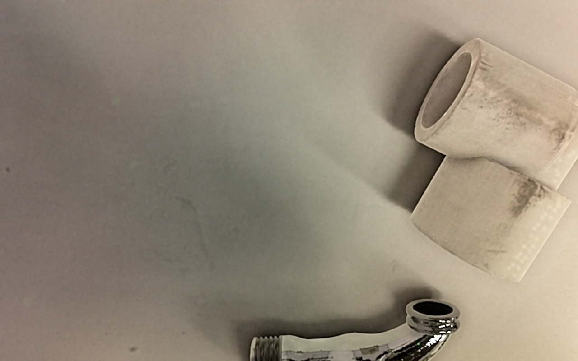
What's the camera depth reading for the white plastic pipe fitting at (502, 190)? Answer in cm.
~11.7 cm
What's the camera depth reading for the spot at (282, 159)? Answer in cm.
~14.9 cm
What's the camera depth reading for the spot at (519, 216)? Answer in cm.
~11.6 cm
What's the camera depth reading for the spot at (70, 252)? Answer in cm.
~15.6 cm
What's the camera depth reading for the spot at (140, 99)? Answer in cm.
~14.3 cm
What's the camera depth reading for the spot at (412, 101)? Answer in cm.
~14.5 cm
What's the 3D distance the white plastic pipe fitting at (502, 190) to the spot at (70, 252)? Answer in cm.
~14.5 cm
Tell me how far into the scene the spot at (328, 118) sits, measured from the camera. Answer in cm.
~14.6 cm
